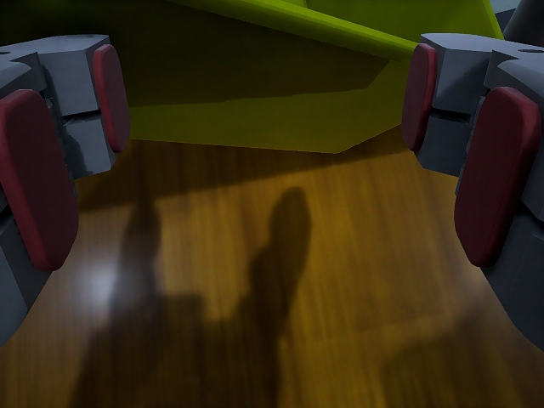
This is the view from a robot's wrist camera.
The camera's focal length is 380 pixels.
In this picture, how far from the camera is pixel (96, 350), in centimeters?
Estimated at 33.9 cm.
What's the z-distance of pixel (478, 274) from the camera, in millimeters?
That's 283 mm.
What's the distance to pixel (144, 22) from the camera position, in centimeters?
The depth is 13.5 cm.
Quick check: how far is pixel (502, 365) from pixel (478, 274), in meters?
Around 0.064 m, point to point.
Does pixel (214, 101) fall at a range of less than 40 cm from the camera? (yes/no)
Yes
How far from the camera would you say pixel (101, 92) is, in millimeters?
Depth: 107 mm.
